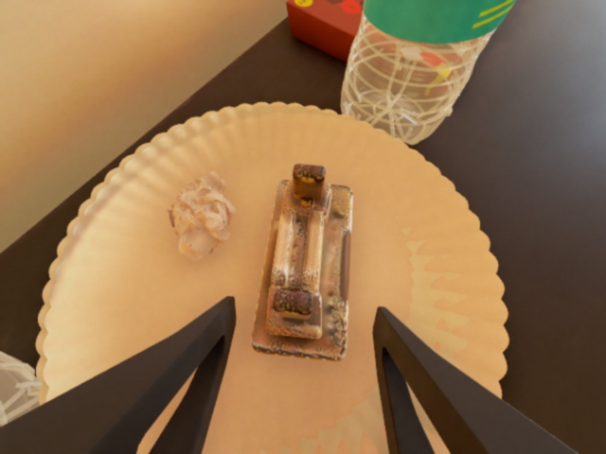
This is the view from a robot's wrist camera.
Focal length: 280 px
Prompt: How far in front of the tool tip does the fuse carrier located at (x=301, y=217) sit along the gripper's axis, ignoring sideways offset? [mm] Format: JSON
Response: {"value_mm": 20}

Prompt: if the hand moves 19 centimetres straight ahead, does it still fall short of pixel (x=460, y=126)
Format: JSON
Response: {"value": false}

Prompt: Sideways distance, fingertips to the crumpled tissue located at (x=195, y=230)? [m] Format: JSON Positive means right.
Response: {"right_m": -0.048}

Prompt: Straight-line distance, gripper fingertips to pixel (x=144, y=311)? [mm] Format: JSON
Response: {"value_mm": 76}

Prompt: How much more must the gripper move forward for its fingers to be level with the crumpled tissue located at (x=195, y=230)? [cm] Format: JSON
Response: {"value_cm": 1.8}

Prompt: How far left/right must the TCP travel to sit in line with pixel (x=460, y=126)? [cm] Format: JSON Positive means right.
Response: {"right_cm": 10.3}

